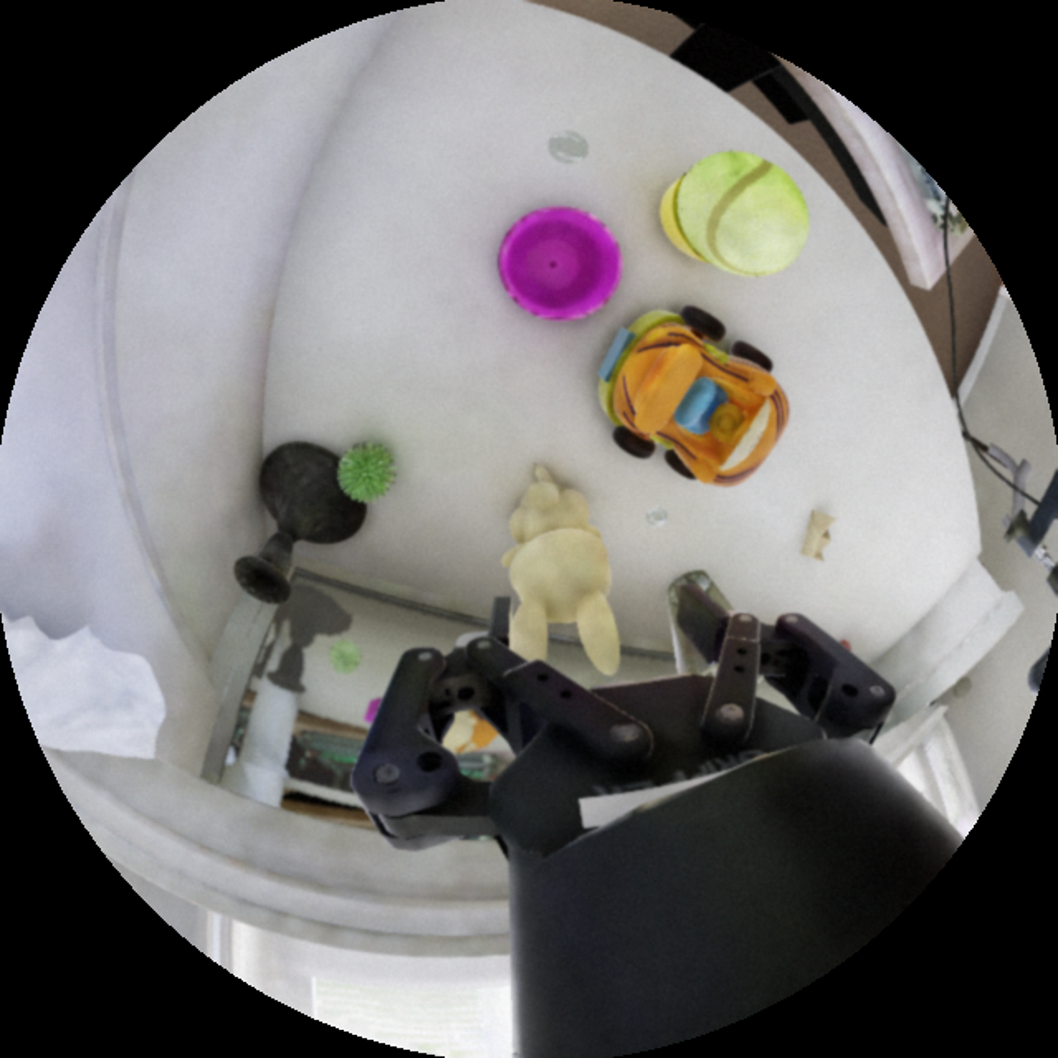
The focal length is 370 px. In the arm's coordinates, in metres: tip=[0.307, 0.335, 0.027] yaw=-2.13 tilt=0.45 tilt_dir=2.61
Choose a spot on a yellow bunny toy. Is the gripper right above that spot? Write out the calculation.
Yellow bunny toy: pixel (557, 543)
Where the gripper would land: (579, 540)
Gap right in the picture ≈ -0.013 m
Gap up in the picture ≈ -0.001 m
Picture right, in the arm's axes = (cos(yaw), sin(yaw)) = (cos(-2.13), sin(-2.13)) = (-0.531, -0.848)
Picture up, in the arm's axes = (-sin(yaw), cos(yaw)) = (0.848, -0.531)
Move = gap right × picture right + gap up × picture up = -0.013 × (-0.531, -0.848) + (-0.001) × (0.848, -0.531) = (0.006, 0.012) m
New position = tip + move = (0.307, 0.335) + (0.006, 0.012) = (0.313, 0.347) m
Distance to move = √(0.006² + 0.012²) = 0.013 m
Lined up (within 0.02 m)? 0.013 < 0.02, so yes
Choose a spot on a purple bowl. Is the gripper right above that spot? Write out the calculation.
Purple bowl: pixel (548, 278)
Where the gripper would land: (579, 540)
Gap right in the picture ≈ -0.010 m
Gap up in the picture ≈ 0.132 m
Picture right, in the arm's axes = (cos(yaw), sin(yaw)) = (cos(-2.13), sin(-2.13)) = (-0.531, -0.848)
Picture up, in the arm's axes = (-sin(yaw), cos(yaw)) = (0.848, -0.531)
Move = gap right × picture right + gap up × picture up = -0.010 × (-0.531, -0.848) + 0.132 × (0.848, -0.531) = (0.117, -0.062) m
New position = tip + move = (0.307, 0.335) + (0.117, -0.062) = (0.424, 0.273) m
Distance to move = √(0.117² + (-0.062)²) = 0.132 m
Lined up (within 0.02 m)? 0.132 ≥ 0.02, so no
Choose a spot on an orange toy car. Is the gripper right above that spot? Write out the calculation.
Orange toy car: pixel (711, 425)
Where the gripper would land: (579, 540)
Gap right in the picture ≈ 0.076 m
Gap up in the picture ≈ 0.060 m
Picture right, in the arm's axes = (cos(yaw), sin(yaw)) = (cos(-2.13), sin(-2.13)) = (-0.531, -0.848)
Picture up, in the arm's axes = (-sin(yaw), cos(yaw)) = (0.848, -0.531)
Move = gap right × picture right + gap up × picture up = 0.076 × (-0.531, -0.848) + 0.060 × (0.848, -0.531) = (0.011, -0.096) m
New position = tip + move = (0.307, 0.335) + (0.011, -0.096) = (0.318, 0.239) m
Distance to move = √(0.011² + (-0.096)²) = 0.097 m
Lined up (within 0.02 m)? 0.097 ≥ 0.02, so no
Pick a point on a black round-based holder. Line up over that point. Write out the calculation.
Black round-based holder: pixel (285, 488)
Where the gripper would land: (579, 540)
Gap right in the picture ≈ -0.200 m
Gap up in the picture ≈ 0.019 m
Picture right, in the arm's axes = (cos(yaw), sin(yaw)) = (cos(-2.13), sin(-2.13)) = (-0.531, -0.848)
Picture up, in the arm's axes = (-sin(yaw), cos(yaw)) = (0.848, -0.531)
Move = gap right × picture right + gap up × picture up = -0.200 × (-0.531, -0.848) + 0.019 × (0.848, -0.531) = (0.122, 0.160) m
New position = tip + move = (0.307, 0.335) + (0.122, 0.160) = (0.429, 0.495) m
Distance to move = √(0.122² + 0.160²) = 0.201 m
Lined up before the move (within 0.02 m)? 0.201 ≥ 0.02, so no
